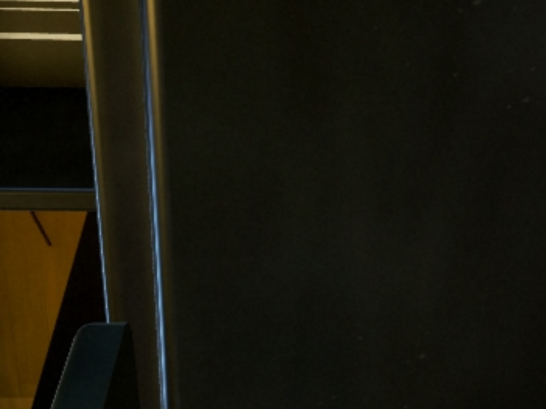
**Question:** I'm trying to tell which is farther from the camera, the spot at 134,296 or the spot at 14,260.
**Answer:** The spot at 14,260 is further.

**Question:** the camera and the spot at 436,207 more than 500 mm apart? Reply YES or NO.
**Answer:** NO

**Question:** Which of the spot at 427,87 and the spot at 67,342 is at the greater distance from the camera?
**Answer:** That would be the spot at 67,342.

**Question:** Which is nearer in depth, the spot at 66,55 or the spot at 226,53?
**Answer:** Closer: the spot at 226,53

